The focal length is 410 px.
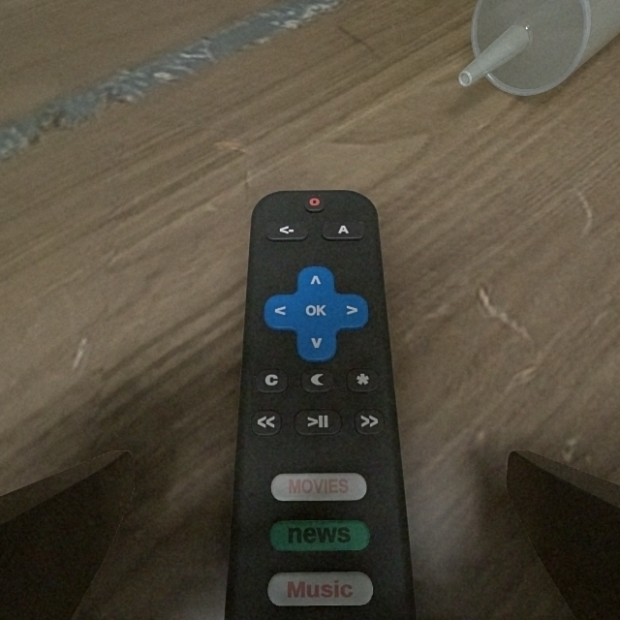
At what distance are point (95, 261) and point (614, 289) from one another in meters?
0.176

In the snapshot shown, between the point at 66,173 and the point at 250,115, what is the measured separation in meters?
0.076

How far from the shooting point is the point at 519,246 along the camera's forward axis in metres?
0.145

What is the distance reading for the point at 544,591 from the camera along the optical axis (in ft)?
0.334

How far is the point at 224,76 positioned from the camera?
0.185 m

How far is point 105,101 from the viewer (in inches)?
7.02

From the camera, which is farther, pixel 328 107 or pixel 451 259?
pixel 328 107

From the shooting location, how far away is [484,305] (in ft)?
0.444

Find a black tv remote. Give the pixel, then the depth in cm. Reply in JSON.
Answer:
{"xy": [353, 522], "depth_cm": 9.1}

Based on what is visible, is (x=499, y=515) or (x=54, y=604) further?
(x=499, y=515)

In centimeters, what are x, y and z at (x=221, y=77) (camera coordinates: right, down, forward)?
(-4.0, -10.4, 18.5)

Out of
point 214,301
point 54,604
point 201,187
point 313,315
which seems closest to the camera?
point 54,604

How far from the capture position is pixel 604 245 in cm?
14.5

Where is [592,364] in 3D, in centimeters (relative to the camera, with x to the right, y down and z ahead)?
(8.6, 1.7, 12.6)

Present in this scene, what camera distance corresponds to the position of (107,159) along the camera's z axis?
164mm

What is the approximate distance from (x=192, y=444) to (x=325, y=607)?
54mm

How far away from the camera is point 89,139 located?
0.168 m

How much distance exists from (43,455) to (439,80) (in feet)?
0.673
